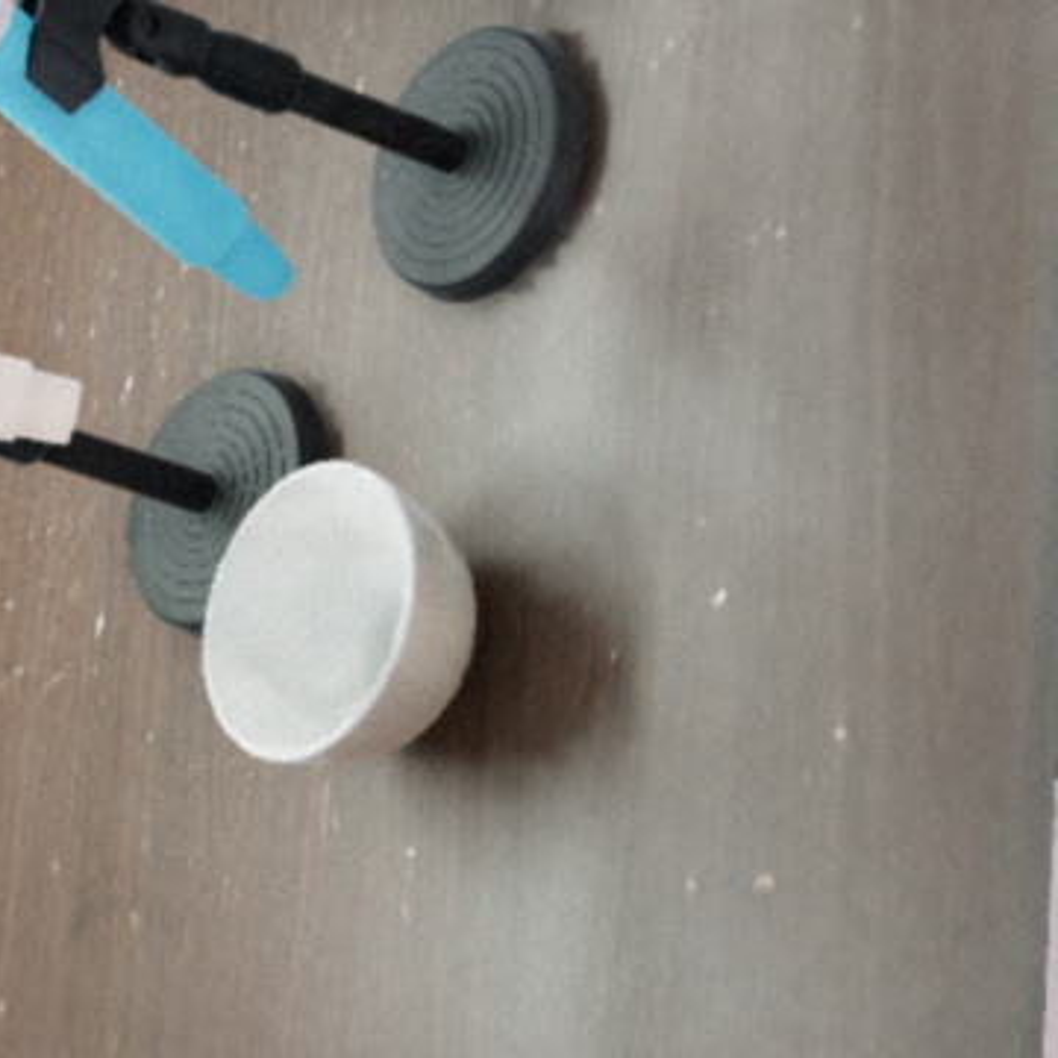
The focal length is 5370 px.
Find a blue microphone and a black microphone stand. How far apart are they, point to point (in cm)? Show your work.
Blue microphone: pixel (127, 168), depth ≈ 197.9 cm
Black microphone stand: pixel (445, 145), depth ≈ 208.5 cm
Difference in the image plane ≈ 12.4 cm
Depth difference = 208.5 - 197.9 = 10.6 cm
Straight-line distance = √(difference in the image plane² + depth difference²) = √(12.4² + 10.6²) = 16.3 cm
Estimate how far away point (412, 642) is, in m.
1.986
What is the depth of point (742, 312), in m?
1.980
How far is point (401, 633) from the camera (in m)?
1.982
